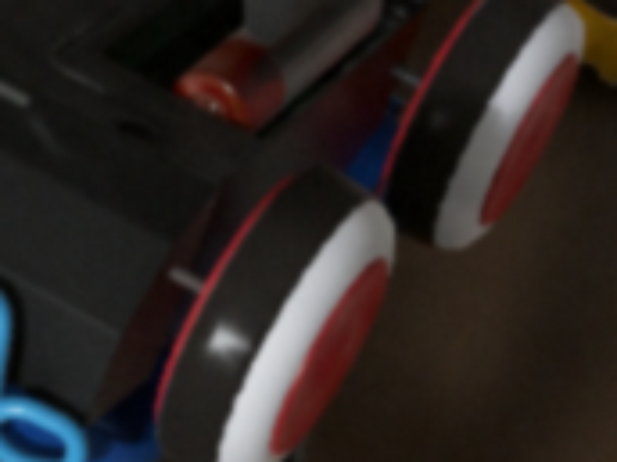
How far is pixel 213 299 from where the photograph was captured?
1.338 feet

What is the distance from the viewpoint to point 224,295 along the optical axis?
0.41 m

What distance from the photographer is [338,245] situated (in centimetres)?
41.3

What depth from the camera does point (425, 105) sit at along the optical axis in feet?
1.56

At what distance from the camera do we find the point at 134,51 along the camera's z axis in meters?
0.47

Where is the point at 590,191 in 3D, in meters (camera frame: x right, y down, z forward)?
(0.065, -0.009, 0.683)

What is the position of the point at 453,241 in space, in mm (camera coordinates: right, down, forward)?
(24, 2, 493)

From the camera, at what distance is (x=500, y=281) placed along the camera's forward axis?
68.0 cm

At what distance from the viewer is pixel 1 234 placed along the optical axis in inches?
16.94

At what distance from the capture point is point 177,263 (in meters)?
0.43

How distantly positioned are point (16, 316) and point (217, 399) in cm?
3.8
